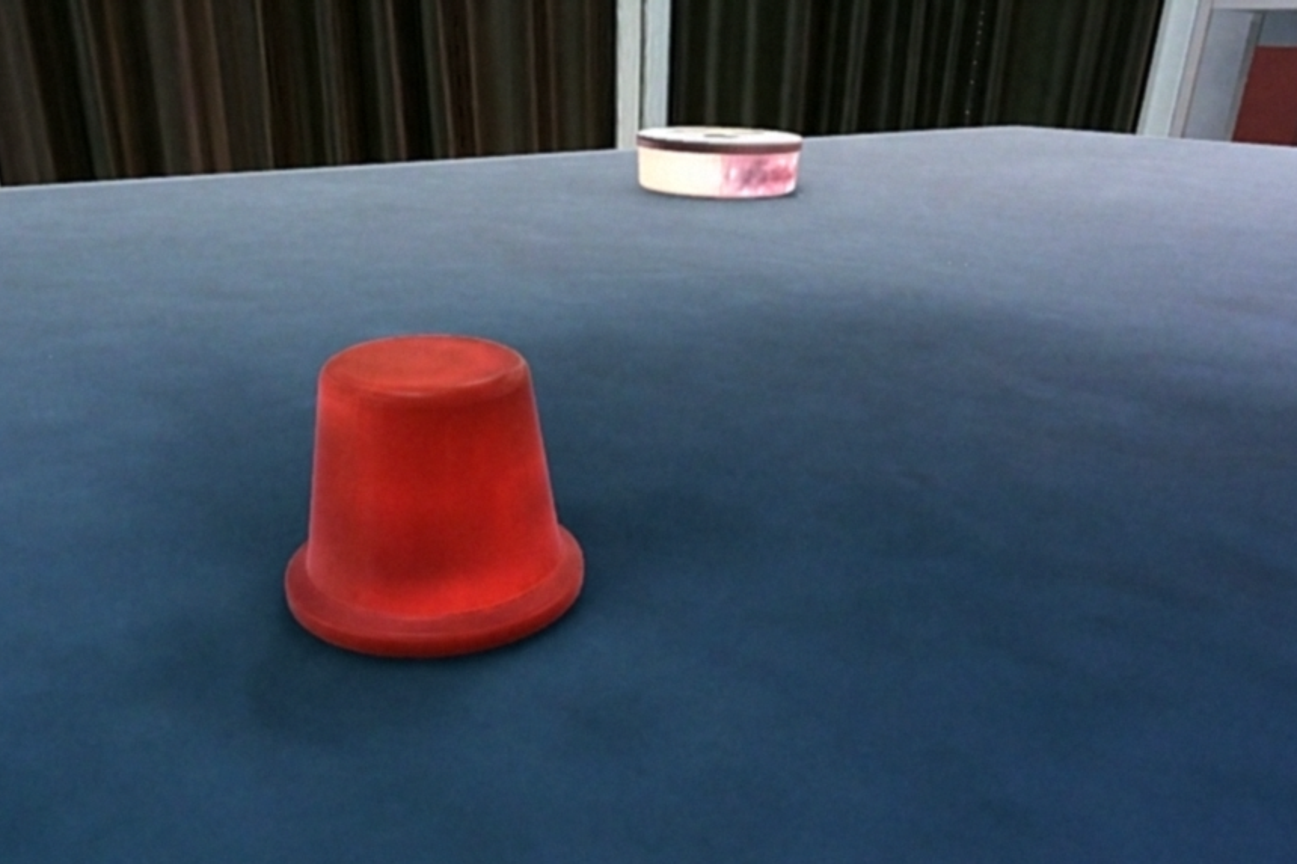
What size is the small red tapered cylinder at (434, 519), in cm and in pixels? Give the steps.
Actual size ≈ 3.6 cm
Edge pixels: (434, 334), (434, 657)
Size in the image = 657 - 334 = 323 px
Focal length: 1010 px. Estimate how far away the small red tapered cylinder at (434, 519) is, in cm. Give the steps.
Distance = focal length · actual size / size in the image = 1010 · 3.6 / 323 = 11.3 cm
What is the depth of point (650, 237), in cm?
32.8
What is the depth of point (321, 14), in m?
0.651
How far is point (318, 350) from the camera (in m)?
0.203
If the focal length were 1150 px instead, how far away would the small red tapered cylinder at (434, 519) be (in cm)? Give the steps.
Distance = focal length · actual size / size in the image = 1150 · 3.6 / 323 = 12.8 cm
